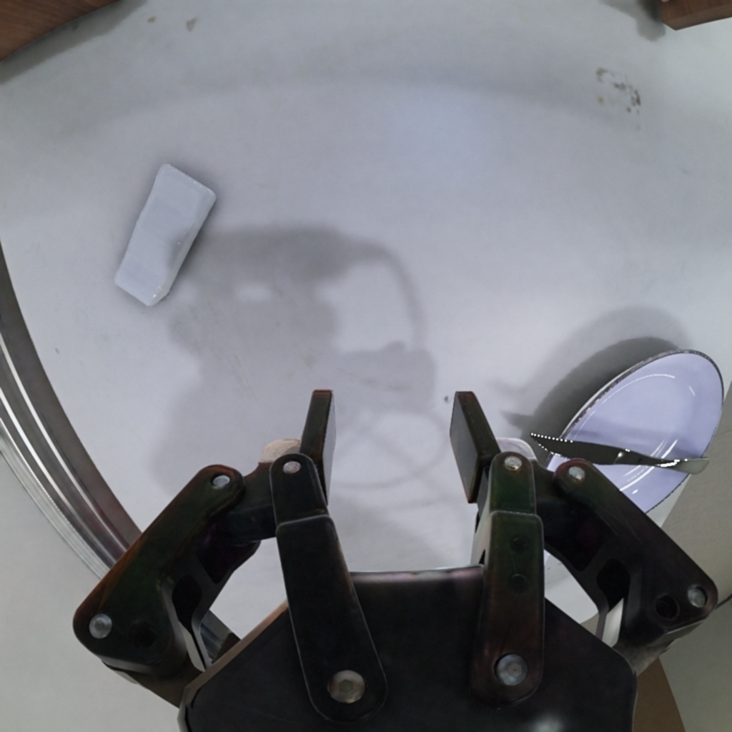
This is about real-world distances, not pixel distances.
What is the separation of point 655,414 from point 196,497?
11.95 inches

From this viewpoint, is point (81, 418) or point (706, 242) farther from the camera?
point (81, 418)

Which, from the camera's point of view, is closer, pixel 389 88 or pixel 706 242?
pixel 389 88

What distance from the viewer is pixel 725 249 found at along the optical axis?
17.1 cm

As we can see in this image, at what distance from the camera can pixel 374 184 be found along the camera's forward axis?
0.546ft

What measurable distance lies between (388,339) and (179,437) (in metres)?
0.17

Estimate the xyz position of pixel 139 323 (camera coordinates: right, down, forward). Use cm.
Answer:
(-14.1, -2.6, 19.8)

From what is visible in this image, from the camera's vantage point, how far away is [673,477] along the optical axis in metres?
0.24

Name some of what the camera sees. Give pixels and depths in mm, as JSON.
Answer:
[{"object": "table knife", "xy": [577, 448], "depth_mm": 203}]

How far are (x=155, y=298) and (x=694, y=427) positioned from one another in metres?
0.41

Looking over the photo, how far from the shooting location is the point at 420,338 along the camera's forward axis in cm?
20.7

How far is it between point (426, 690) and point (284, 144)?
8.00 inches

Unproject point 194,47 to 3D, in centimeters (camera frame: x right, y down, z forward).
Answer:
(-8.9, -16.5, 12.5)

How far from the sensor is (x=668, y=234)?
6.74 inches

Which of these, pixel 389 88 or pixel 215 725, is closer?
pixel 215 725

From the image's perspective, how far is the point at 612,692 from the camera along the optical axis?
3.5cm

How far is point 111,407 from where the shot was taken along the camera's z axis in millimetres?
228

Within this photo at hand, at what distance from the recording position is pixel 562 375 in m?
0.22
